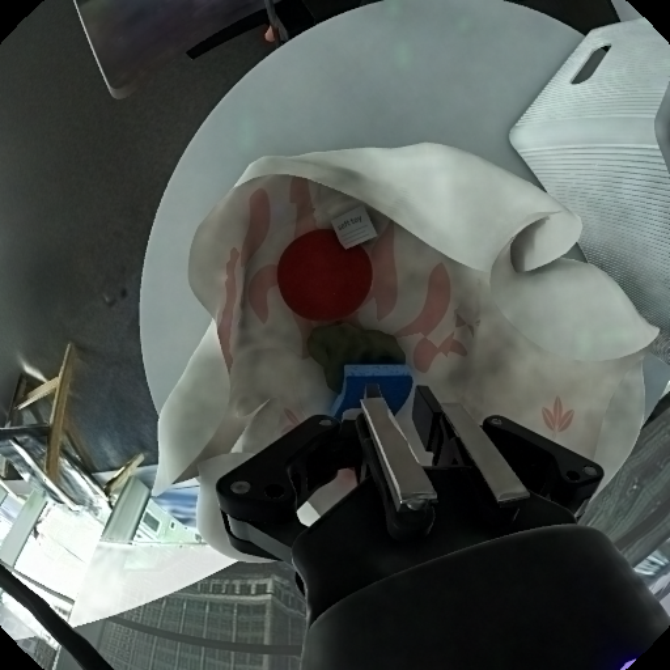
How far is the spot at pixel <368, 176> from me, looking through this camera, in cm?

Around 16.4 centimeters.

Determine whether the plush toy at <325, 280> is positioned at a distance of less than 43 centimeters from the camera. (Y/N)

Y.

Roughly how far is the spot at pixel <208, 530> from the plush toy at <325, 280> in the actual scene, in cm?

Around 18.1 centimeters.

